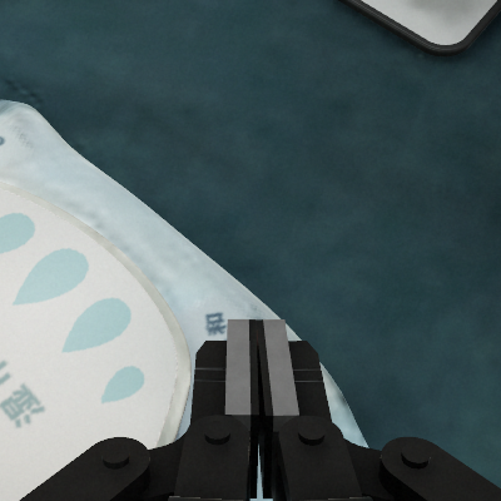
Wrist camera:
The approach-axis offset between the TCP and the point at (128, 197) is 3.0 inches.
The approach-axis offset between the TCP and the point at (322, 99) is 6.5 inches.
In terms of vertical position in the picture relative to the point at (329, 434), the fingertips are further up.
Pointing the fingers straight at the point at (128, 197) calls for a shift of 1.5 inches left and 0.4 inches up.
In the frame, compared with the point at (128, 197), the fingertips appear lower.
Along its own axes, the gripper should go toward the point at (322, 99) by 1.3 inches right and 0.6 inches up.
